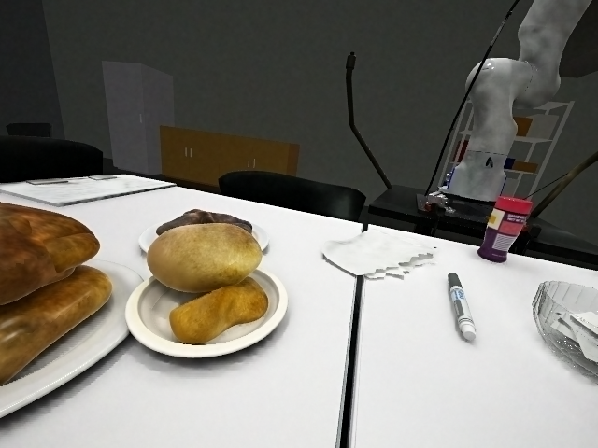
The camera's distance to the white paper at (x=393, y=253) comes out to 41 cm.
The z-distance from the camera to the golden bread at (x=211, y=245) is 22 cm.
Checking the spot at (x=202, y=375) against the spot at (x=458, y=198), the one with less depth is the spot at (x=202, y=375).
